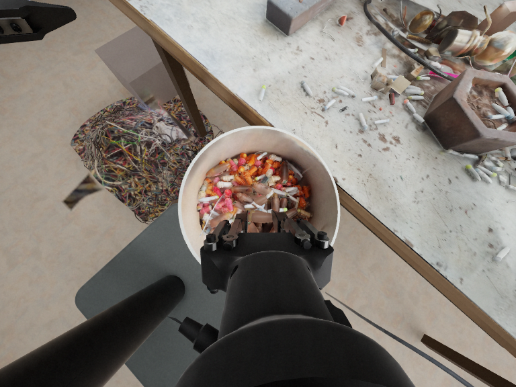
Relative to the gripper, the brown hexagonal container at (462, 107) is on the right.
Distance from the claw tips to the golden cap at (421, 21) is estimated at 42.2 centimeters.
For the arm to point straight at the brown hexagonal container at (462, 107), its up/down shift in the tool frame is 13.8 centimeters up.
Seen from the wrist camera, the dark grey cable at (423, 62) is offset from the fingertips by 26.6 centimeters to the right.
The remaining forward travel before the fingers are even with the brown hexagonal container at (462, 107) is 0.5 centimeters.
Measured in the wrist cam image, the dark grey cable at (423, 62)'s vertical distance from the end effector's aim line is 22.4 centimeters up.
